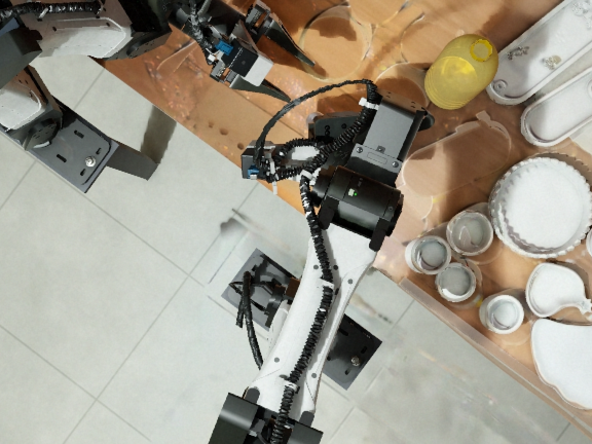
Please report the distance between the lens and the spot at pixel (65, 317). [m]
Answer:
2.07 m
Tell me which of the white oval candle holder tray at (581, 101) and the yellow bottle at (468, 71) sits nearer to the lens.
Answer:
The yellow bottle
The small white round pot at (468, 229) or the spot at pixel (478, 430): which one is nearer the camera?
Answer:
The small white round pot at (468, 229)
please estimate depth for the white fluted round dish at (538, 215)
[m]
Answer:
1.24 m
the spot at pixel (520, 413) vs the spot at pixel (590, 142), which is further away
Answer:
The spot at pixel (520, 413)
